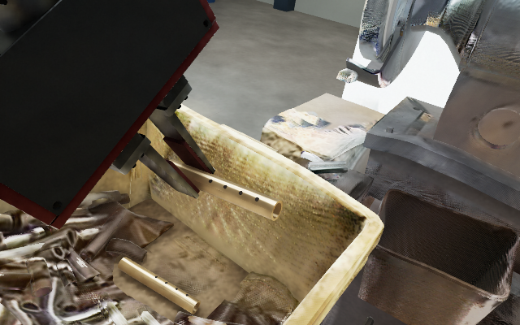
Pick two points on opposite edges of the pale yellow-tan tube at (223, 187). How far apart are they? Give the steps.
Real size ≈ 1.5 cm
Endpoints: (220, 198), (227, 180)
Size in the image = √((227 - 220)² + (198 - 180)²) = 19 px
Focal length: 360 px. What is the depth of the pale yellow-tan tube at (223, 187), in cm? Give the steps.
Distance = focal length × real size / size in the image = 360 × 1.5 / 19 = 28.4 cm
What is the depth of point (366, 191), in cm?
59.1
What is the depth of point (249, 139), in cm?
38.3
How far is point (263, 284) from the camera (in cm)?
40.1
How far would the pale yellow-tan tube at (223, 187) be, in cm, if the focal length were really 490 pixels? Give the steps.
Distance = focal length × real size / size in the image = 490 × 1.5 / 19 = 38.7 cm
